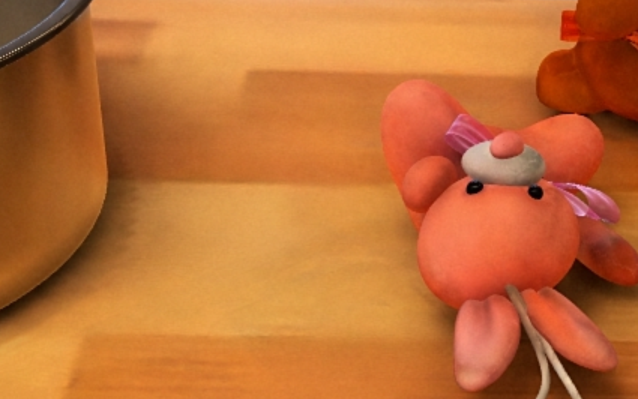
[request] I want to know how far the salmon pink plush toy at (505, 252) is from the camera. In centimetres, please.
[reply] ~28.0 cm
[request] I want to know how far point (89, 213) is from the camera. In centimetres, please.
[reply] ~32.8 cm
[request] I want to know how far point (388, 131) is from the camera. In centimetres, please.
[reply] ~30.8 cm
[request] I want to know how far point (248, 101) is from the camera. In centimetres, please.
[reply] ~38.9 cm
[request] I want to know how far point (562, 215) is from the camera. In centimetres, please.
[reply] ~28.7 cm
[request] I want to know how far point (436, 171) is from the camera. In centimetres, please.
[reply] ~29.5 cm
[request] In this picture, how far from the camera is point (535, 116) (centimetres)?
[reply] ~37.9 cm
